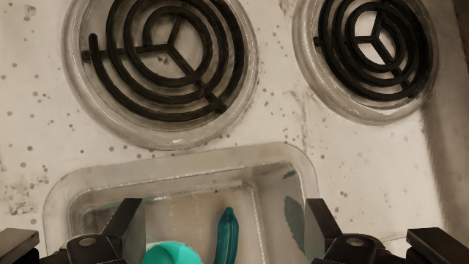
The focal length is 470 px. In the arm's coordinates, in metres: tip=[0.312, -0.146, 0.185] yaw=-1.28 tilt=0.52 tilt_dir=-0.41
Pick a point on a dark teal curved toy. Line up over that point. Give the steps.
Dark teal curved toy: at (226, 235)
Spot straight below the gripper: (141, 214)
Error right in the picture ≈ 0.063 m
Error up in the picture ≈ -0.017 m
Picture right, in the arm's axes = (cos(yaw), sin(yaw)) = (cos(-1.28), sin(-1.28)) = (0.287, -0.958)
Picture up, in the arm's axes = (-sin(yaw), cos(yaw)) = (0.958, 0.287)
Move = error right × picture right + error up × picture up = 0.063 × (0.287, -0.958) + (-0.017) × (0.958, 0.287) = (0.002, -0.065) m
Target = tip + move = (0.312, -0.146) + (0.002, -0.065) = (0.314, -0.211) m
Distance to move = √(0.002² + (-0.065)²) = 0.065 m
Lined up before the move (within 0.02 m)? 0.065 ≥ 0.02, so no
